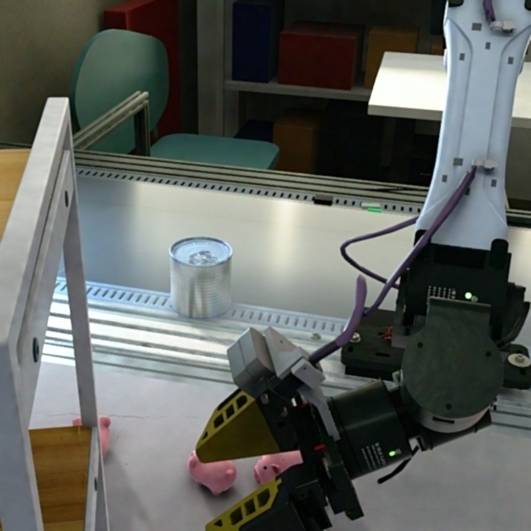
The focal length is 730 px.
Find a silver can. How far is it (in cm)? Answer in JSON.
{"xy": [206, 262], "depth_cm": 84.6}
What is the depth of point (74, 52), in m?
2.144
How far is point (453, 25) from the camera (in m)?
0.512
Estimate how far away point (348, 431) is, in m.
0.478
